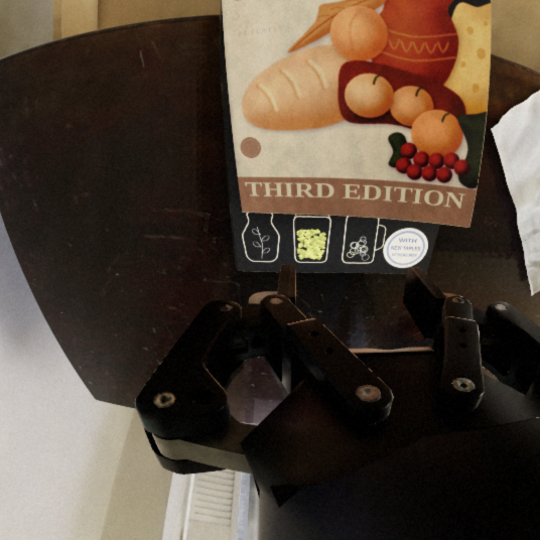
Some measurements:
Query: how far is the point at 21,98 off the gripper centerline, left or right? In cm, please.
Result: 25.6 centimetres to the left
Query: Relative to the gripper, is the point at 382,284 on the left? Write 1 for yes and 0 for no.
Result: 0
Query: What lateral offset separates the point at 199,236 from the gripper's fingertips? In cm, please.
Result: 10.6 centimetres to the left
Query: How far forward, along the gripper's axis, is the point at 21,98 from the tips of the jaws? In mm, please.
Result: 57 millimetres
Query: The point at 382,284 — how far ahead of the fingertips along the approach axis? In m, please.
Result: 0.100 metres
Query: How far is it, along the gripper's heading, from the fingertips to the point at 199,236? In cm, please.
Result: 8.8 centimetres
